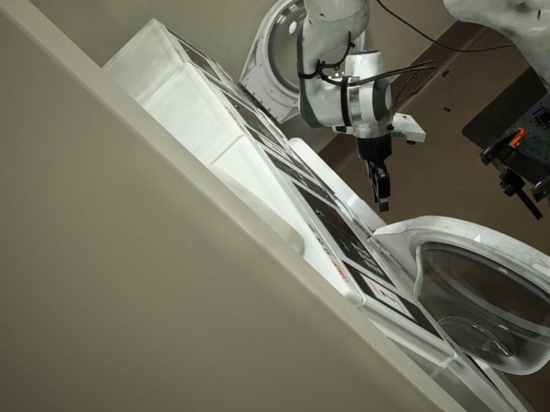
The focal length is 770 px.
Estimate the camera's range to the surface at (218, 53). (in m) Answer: Looks like 3.22 metres.
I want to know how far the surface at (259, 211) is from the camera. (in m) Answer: Depth: 1.23 metres.
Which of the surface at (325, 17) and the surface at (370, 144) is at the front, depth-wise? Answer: The surface at (325, 17) is nearer the lens.
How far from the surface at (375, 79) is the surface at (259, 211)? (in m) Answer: My estimate is 0.42 metres.
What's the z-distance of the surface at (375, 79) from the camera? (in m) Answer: 1.48 metres.
